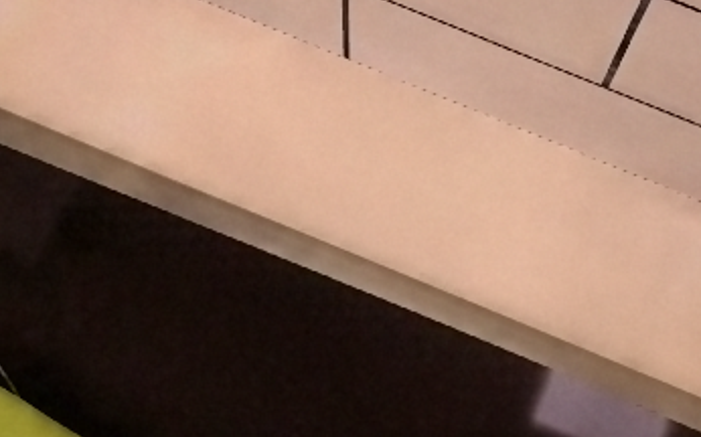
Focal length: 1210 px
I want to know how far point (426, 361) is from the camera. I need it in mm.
228 mm
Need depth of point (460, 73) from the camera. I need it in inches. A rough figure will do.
9 in
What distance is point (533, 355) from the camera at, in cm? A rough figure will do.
23 cm
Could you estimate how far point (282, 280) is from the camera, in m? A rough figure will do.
0.23 m
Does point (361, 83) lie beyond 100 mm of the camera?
Yes
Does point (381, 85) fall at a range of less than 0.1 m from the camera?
No
